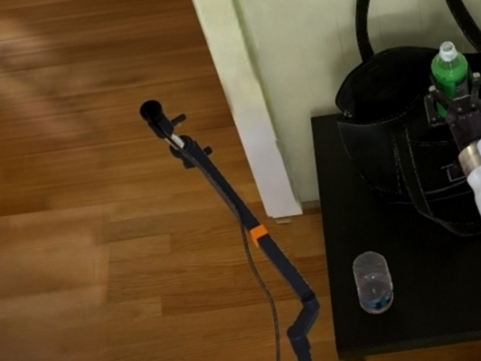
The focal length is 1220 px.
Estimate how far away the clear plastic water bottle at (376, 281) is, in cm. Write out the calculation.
Physical size: about 6.7 cm
Edges: (357, 286), (391, 279)
Size in the image = sqrt((391 - 357)^2 + (286 - 279)^2) = 35 px
Distance = focal length * physical size / size in the image = 1220 * 6.7 / 35 = 233.5 cm
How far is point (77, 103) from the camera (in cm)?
335.7
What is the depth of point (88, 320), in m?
2.987
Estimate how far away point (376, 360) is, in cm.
283.8
